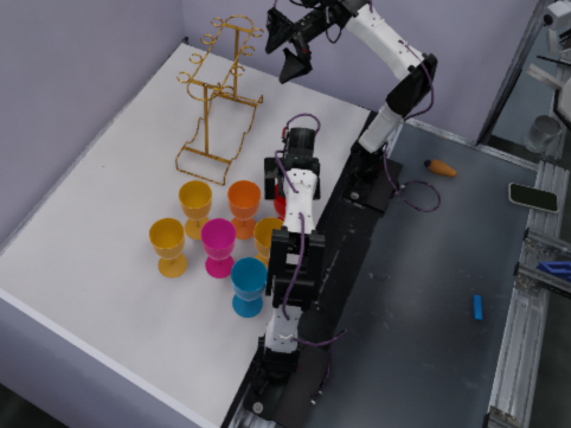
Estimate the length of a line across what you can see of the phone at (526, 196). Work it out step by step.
True size ≈ 13.5 cm
Endpoints: (508, 192), (557, 204)
Size in the image = √((557 − 508)² + (204 − 192)²) = 50 px
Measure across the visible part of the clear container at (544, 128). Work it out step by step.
True size ≈ 11.7 cm
Endpoints: (527, 148), (554, 118)
Size in the image = √((554 − 527)² + (148 − 118)²) = 40 px
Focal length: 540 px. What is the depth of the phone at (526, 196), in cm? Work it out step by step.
Distance = focal length × true size ÷ size in the image = 540 × 13.5 ÷ 50 = 145.8 cm
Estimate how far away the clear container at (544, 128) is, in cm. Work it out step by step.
Distance = focal length × true size ÷ size in the image = 540 × 11.7 ÷ 40 = 157.9 cm
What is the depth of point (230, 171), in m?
1.58
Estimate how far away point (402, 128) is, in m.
1.70
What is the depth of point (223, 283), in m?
1.36
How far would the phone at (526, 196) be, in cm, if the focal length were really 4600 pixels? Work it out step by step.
Distance = focal length × true size ÷ size in the image = 4600 × 13.5 ÷ 50 = 1242.0 cm
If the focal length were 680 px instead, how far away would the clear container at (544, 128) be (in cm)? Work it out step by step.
Distance = focal length × true size ÷ size in the image = 680 × 11.7 ÷ 40 = 198.9 cm
